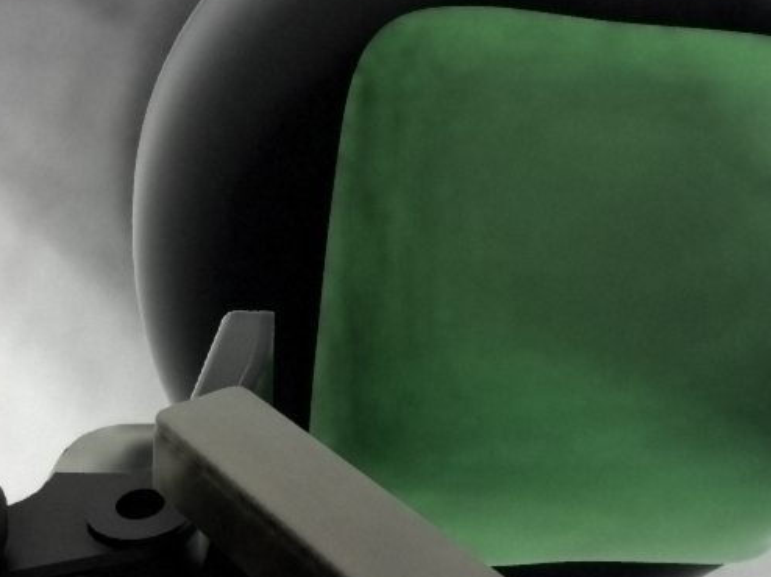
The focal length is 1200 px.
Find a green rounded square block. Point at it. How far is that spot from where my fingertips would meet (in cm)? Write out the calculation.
Where the fingertips would meet: pixel (585, 349), depth ≈ 17.4 cm
Green rounded square block: pixel (556, 240), depth ≈ 16.7 cm
Ahead = object depth - fingertip depth = 16.7 - 17.4 = -0.7 cm
Right of the fingertips ≈ -0.5 cm
Down from the fingertips ≈ -1.6 cm
Total distance = sqrt(ahead^2 + right^2 + down^2) = sqrt((-0.7)^2 + (-0.5)^2 + (-1.6)^2) = 1.8 cm
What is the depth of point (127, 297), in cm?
27.8
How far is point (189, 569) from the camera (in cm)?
11.2
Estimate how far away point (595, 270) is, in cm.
16.7
